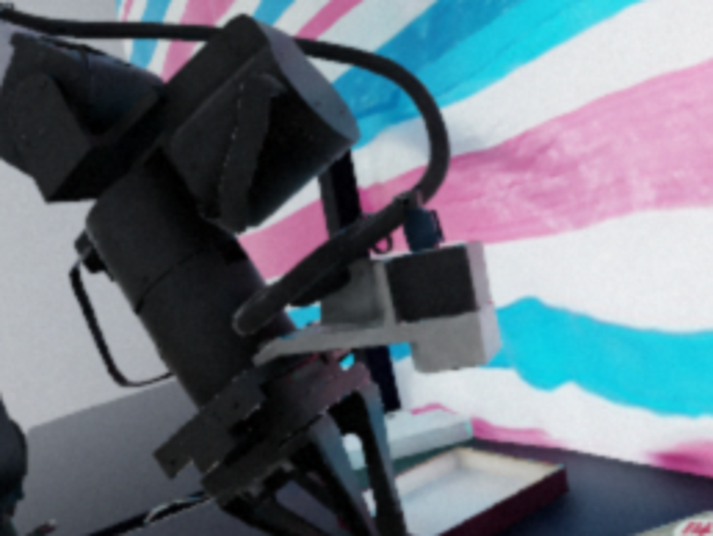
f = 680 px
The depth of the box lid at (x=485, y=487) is 481 mm.
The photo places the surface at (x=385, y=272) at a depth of 248 mm.
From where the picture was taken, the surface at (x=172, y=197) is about 289 mm away.
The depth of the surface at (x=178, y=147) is 273 mm.
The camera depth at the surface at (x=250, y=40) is 267 mm.
